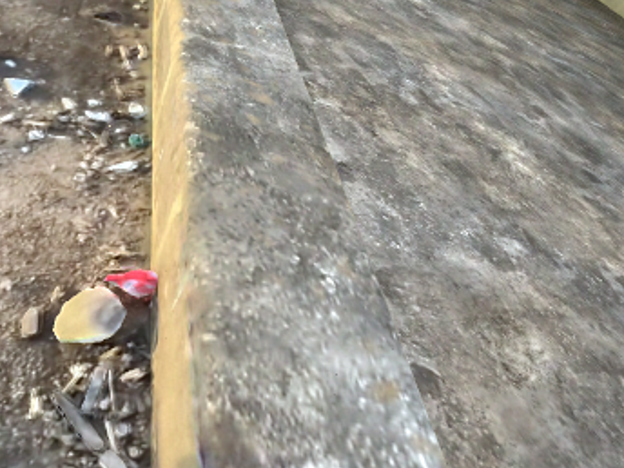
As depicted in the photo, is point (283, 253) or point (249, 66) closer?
point (283, 253)

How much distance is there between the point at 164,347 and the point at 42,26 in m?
1.066

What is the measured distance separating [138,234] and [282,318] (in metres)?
0.407

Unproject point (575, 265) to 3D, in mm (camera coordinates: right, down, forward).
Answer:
(492, 65, 1178)

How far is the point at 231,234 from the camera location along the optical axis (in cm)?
77.2

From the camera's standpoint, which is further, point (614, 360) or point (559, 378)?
point (614, 360)

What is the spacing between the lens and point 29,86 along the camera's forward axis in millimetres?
1138

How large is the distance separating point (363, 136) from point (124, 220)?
1.742 ft

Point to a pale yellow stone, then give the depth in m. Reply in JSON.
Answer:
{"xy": [84, 320], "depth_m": 0.735}

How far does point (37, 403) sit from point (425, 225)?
2.344 ft

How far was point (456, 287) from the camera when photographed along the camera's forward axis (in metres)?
0.935

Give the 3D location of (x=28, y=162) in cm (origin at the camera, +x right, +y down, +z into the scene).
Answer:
(-55.3, -14.1, 96.8)

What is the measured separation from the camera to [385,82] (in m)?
1.476

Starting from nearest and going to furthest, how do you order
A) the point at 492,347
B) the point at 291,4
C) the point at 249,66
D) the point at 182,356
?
the point at 182,356 < the point at 492,347 < the point at 249,66 < the point at 291,4

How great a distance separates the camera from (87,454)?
64.8 centimetres

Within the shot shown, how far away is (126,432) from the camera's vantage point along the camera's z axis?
0.690 m

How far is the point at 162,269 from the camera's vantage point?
0.841 metres

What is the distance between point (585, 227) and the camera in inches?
52.47
